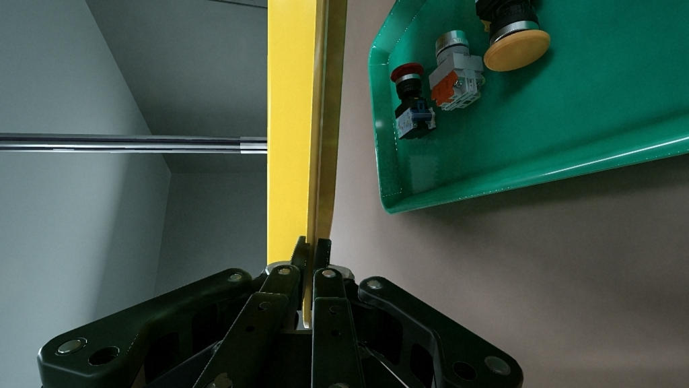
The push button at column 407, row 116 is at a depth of 31 cm.
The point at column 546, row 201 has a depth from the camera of 20 cm.
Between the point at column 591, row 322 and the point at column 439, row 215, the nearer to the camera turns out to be the point at column 591, row 322.
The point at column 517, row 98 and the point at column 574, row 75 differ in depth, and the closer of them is the point at column 574, row 75.
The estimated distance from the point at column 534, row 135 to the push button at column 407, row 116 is 14 cm.
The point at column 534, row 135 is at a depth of 20 cm.
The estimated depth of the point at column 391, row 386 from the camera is 7 cm.
